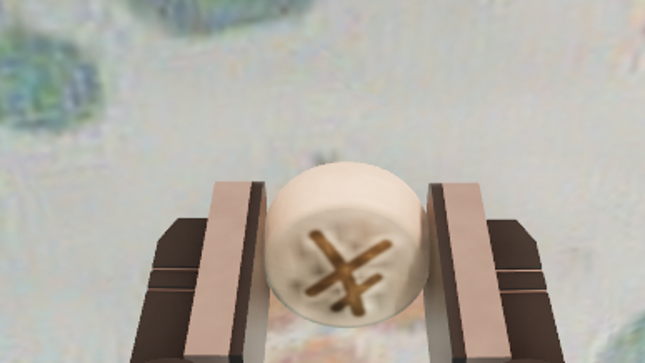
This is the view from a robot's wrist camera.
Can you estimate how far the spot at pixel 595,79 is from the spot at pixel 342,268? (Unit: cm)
6.1 centimeters
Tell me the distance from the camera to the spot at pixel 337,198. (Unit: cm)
15.1 centimeters
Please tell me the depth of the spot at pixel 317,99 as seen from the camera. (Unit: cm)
19.3 centimeters
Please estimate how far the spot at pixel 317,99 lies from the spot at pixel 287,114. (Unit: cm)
0.6 centimeters
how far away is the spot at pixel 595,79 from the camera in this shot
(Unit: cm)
18.9 centimeters
